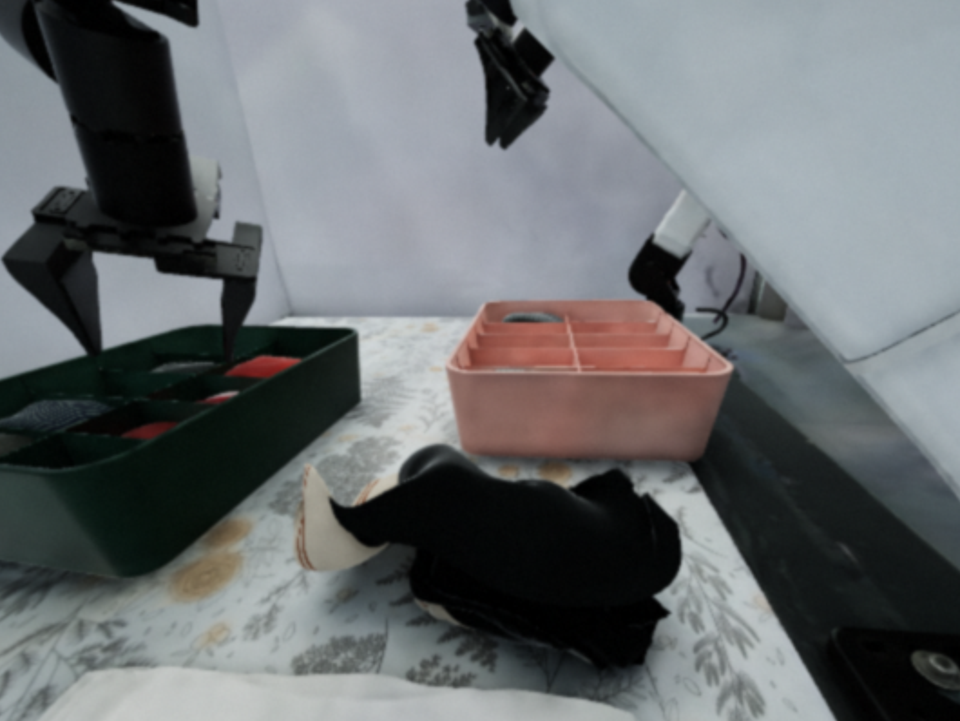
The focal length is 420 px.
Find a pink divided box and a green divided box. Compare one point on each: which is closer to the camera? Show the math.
Pink divided box: at (647, 386), depth ≈ 33.0 cm
Green divided box: at (174, 477), depth ≈ 26.3 cm
Comparison: 26.3 < 33.0
Closer to the camera: green divided box
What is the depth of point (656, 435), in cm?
35.2
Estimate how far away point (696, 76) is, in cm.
8.6
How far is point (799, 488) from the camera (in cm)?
33.1
